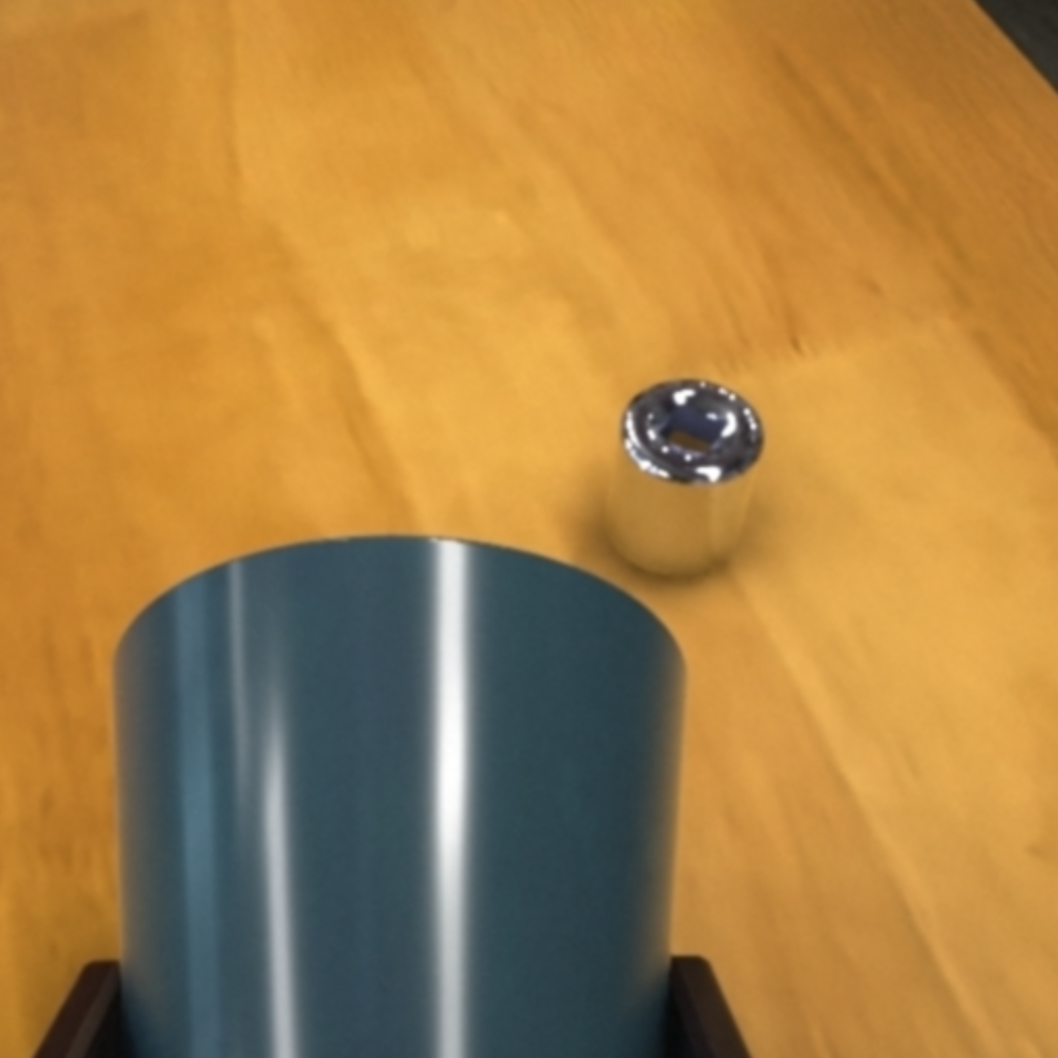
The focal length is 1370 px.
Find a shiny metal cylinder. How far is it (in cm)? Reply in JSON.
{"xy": [677, 487], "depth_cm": 25.0}
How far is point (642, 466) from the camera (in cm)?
25.1
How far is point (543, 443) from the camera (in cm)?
29.2
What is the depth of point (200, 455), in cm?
29.0
